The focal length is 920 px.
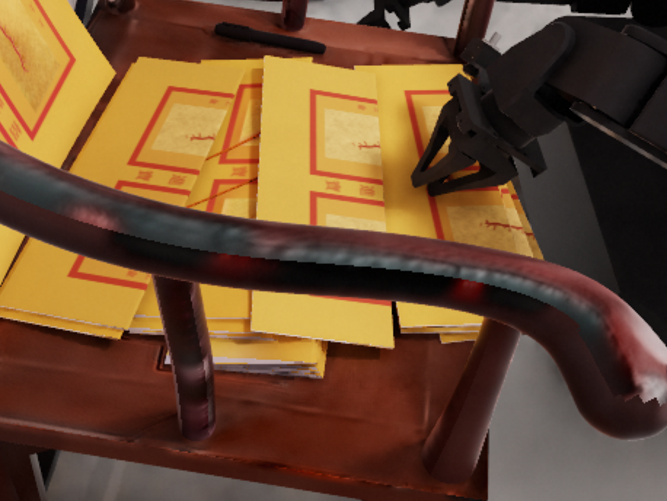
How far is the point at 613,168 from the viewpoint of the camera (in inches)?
49.20

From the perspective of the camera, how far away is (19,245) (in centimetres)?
80.8

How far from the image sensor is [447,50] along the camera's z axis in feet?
3.409

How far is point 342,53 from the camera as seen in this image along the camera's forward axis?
40.14 inches

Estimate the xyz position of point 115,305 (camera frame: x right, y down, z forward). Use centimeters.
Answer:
(-17.9, 4.5, 75.6)

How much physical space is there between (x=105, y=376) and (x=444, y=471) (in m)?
0.275

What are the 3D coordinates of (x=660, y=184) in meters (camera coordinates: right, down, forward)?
(0.433, -0.088, 1.238)

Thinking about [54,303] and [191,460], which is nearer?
[191,460]

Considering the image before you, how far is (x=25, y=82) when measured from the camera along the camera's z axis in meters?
0.829

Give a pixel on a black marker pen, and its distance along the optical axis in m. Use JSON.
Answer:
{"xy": [283, 42], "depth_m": 1.004}

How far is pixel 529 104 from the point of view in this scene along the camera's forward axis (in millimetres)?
760

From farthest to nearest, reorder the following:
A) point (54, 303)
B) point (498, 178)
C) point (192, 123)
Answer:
point (192, 123), point (498, 178), point (54, 303)

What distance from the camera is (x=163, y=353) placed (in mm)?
753

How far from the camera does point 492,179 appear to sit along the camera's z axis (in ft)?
2.695

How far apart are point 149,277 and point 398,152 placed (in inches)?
11.05

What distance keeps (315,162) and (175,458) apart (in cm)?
30.6

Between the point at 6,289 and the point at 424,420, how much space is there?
0.363m

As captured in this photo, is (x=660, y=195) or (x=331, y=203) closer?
(x=331, y=203)
